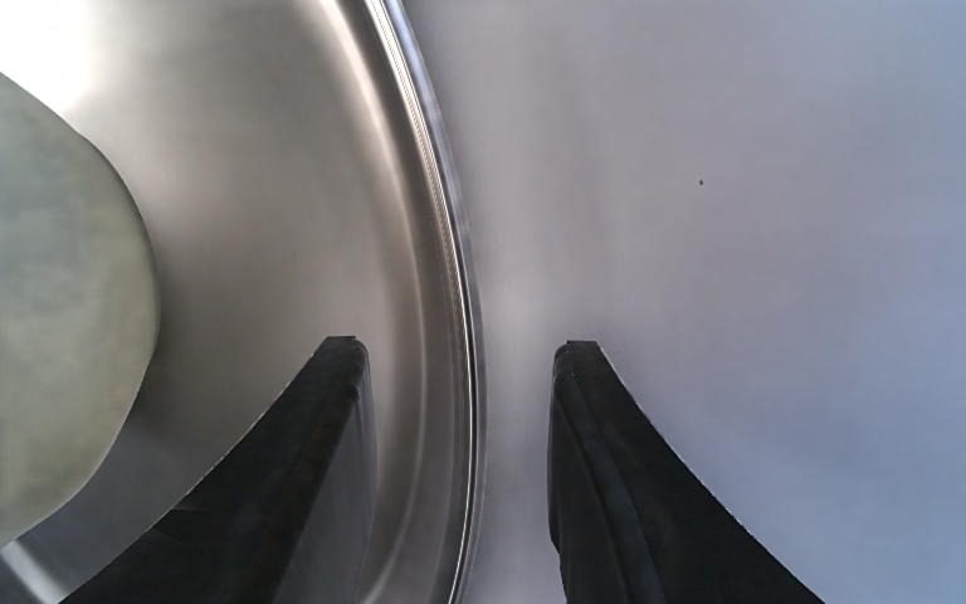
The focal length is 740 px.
If you want to line up with pixel x=40, y=476, is it a left or a right move?
Answer: Left
Does pixel x=613, y=179 lie on the left-hand or right-hand side of the gripper?
Answer: Right
Do you know how far the fingertips are from pixel x=389, y=40 in centimetres?
Answer: 4.7 cm
